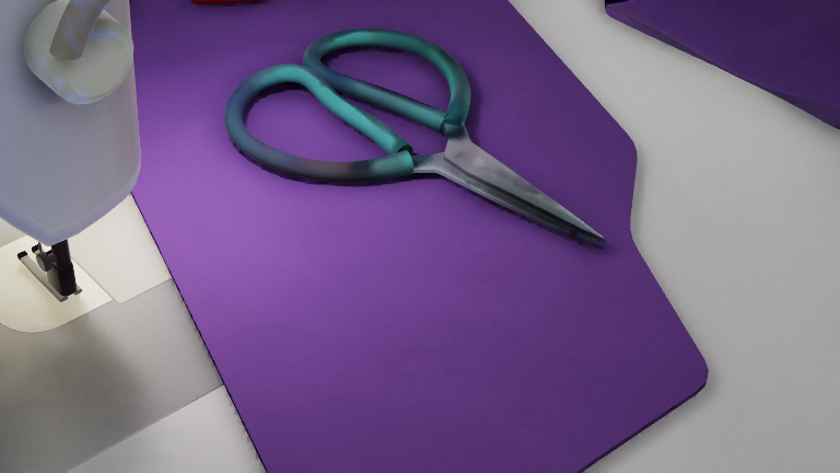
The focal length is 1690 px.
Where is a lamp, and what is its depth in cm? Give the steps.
Pixel: (80, 38)
Edge pixels: (24, 52), (133, 52)
Size in pixels = 133 − 24 = 109 px
True size ≈ 3.4 cm
Depth = focal length × true size / size in pixels = 1690 × 3.4 / 109 = 52.7 cm
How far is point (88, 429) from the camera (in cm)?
61.6
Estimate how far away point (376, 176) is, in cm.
71.3
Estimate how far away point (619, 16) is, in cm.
81.9
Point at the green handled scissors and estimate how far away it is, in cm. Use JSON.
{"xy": [483, 172], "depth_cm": 71.3}
